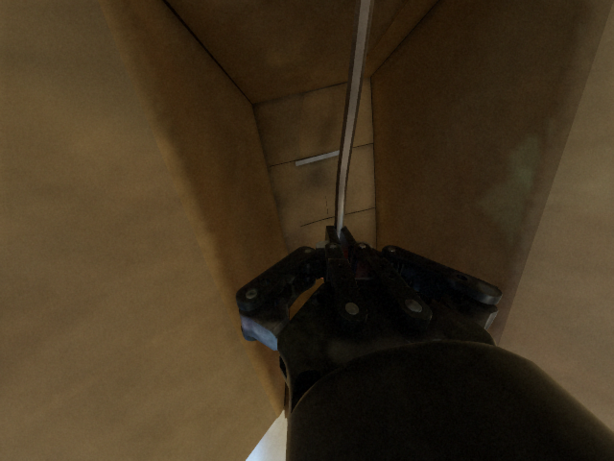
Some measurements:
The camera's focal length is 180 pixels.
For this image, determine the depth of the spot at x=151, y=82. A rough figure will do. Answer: 8 centimeters.
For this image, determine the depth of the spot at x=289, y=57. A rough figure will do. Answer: 19 centimeters.
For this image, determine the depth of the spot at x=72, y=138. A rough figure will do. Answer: 7 centimeters.
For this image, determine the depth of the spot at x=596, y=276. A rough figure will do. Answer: 10 centimeters.
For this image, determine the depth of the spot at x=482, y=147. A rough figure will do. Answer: 14 centimeters.
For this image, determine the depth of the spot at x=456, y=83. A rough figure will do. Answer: 15 centimeters.
